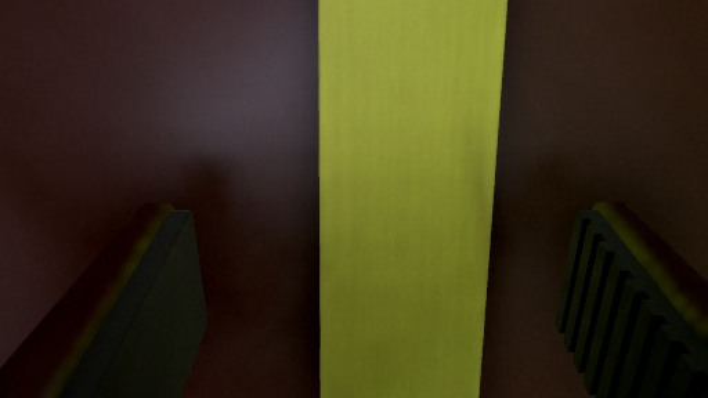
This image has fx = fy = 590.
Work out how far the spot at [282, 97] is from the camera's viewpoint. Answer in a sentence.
It's about 4.1 in away.
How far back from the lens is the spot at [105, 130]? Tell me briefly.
Roughly 4.2 in from the viewpoint.
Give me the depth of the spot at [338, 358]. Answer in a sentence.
It's 4.0 in away.
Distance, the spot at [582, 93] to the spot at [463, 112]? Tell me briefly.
About 1.1 in, straight-line.
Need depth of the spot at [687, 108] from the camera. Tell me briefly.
4.2 in from the camera.
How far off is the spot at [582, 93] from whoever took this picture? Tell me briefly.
Somewhere near 4.2 in.
